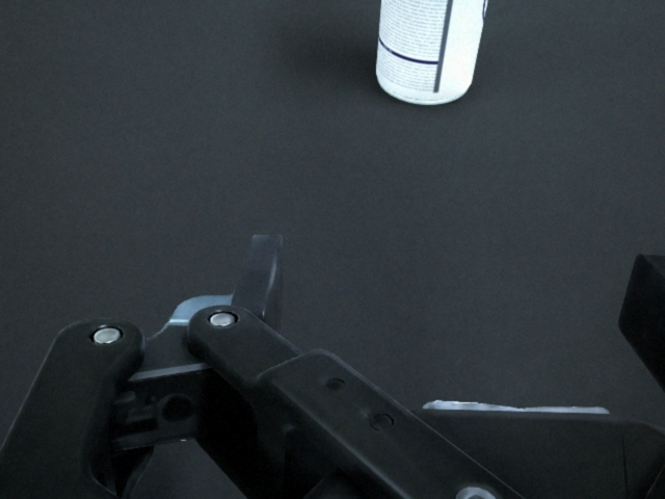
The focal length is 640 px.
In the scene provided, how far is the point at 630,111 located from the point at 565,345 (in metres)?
0.189

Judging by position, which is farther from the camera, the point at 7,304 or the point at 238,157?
the point at 238,157

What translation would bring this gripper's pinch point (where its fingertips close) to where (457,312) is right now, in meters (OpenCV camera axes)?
(0.024, 0.026, 0.104)

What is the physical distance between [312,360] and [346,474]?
18 millimetres

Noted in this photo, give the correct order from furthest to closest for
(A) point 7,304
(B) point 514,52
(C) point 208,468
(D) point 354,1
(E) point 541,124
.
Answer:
(D) point 354,1, (B) point 514,52, (E) point 541,124, (A) point 7,304, (C) point 208,468

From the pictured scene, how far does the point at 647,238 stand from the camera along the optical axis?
308mm

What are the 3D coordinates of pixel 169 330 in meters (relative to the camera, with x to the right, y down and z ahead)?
(-0.030, 0.015, 0.119)

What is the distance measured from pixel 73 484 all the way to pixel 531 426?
63 millimetres

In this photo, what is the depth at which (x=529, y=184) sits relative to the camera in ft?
1.096

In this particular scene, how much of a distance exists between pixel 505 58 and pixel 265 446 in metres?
0.381

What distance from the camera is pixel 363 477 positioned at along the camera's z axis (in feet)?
0.262

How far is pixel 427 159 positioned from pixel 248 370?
0.869ft

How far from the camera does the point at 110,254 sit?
0.294 metres

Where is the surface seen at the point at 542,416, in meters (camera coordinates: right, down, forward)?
(0.032, 0.025, 0.096)

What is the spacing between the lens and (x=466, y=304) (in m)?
0.278

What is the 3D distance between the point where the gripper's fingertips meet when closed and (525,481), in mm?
91

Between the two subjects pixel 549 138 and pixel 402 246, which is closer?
pixel 402 246

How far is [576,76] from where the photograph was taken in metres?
0.409

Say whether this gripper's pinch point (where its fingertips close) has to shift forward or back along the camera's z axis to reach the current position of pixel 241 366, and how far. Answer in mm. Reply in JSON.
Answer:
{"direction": "back", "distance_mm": 70}

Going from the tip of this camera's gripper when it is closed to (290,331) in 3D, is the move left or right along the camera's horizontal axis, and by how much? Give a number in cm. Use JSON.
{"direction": "left", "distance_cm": 4.7}

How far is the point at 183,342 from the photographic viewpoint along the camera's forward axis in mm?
116

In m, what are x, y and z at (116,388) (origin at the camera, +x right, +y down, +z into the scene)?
(-0.033, 0.021, 0.098)

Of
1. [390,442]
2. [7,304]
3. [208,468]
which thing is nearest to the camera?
[390,442]

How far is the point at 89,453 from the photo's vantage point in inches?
3.27

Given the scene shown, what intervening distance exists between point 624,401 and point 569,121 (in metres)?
0.188

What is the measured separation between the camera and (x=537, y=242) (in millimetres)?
304

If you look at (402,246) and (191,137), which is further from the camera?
(191,137)
